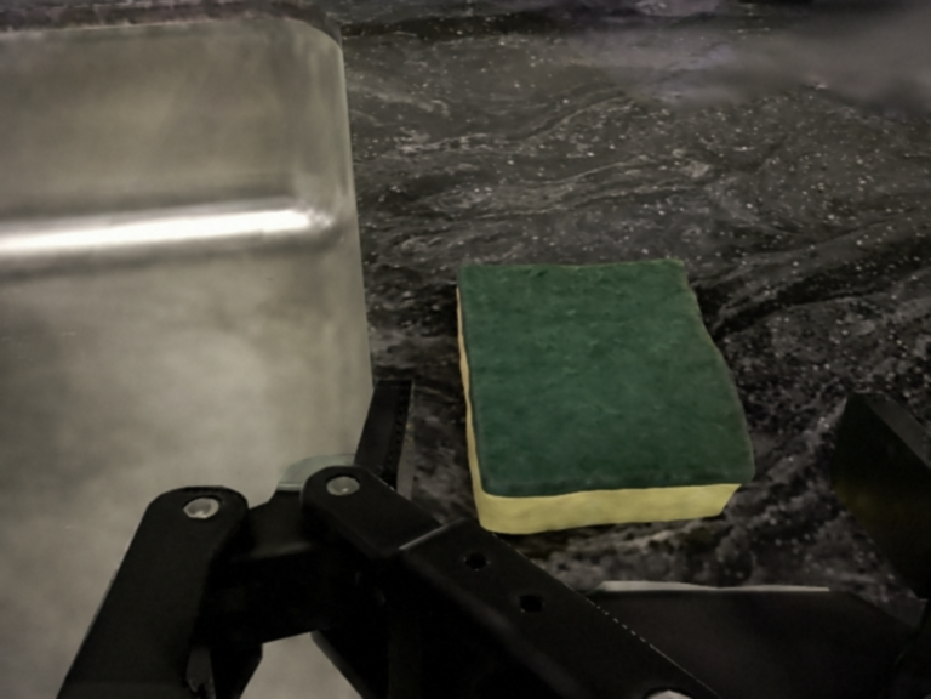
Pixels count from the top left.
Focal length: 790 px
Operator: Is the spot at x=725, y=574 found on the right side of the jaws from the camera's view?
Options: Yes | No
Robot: Yes
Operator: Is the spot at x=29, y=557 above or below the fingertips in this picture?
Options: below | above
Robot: below
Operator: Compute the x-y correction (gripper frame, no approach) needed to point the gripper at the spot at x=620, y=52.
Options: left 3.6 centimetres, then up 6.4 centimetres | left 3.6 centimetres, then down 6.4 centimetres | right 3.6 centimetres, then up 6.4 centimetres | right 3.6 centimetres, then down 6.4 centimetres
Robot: right 3.6 centimetres, then up 6.4 centimetres
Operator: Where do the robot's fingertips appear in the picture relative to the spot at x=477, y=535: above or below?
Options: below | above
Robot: above
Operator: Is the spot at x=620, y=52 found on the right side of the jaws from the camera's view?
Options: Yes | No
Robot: Yes
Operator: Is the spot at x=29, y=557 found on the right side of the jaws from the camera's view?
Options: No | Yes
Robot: No
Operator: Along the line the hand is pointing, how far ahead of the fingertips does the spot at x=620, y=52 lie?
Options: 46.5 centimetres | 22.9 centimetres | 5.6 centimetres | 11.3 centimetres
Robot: 22.9 centimetres
